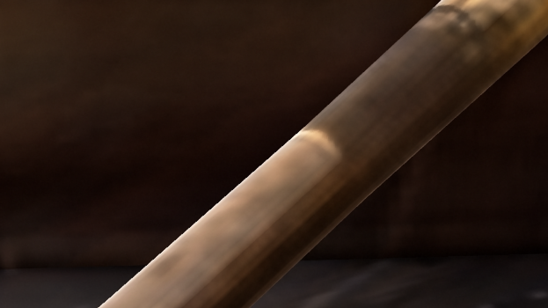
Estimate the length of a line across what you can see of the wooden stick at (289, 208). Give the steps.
Physical size: about 2.2 cm
Edge pixels: (255, 169), (319, 242)
Apparent size = sqrt((319 - 255)^2 + (242 - 169)^2) = 97 px
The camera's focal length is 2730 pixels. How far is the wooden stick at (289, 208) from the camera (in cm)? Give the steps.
Depth = focal length * physical size / apparent size = 2730 * 2.2 / 97 = 61.9 cm
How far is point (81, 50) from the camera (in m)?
0.67
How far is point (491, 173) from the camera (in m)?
0.69
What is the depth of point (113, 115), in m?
0.68
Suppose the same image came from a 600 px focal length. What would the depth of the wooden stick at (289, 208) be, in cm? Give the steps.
Depth = focal length * physical size / apparent size = 600 * 2.2 / 97 = 13.6 cm
